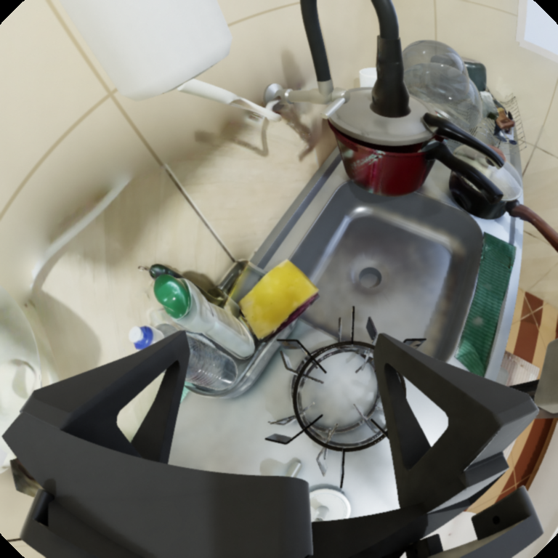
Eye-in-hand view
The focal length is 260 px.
Tell me the distance from the viewpoint to the sponge at pixel (276,301). 40.8 centimetres.
What distance separates the black stove grate at pixel (288,345) from the camera? 33.7 centimetres.
How much distance separates the camera from the metal stove grate at pixel (376,401)? 36.3 centimetres.
Using depth, how far is the metal stove grate at pixel (376,401) from the saucepan at pixel (459,189)? 46.5 centimetres.
Depth estimate for the saucepan at pixel (459,189), please. 45.0 centimetres.
How far is point (448,325) from me, looking through this camera? 45.9 centimetres.
Pick the farther one: point (201,444) or point (318,303). Point (318,303).
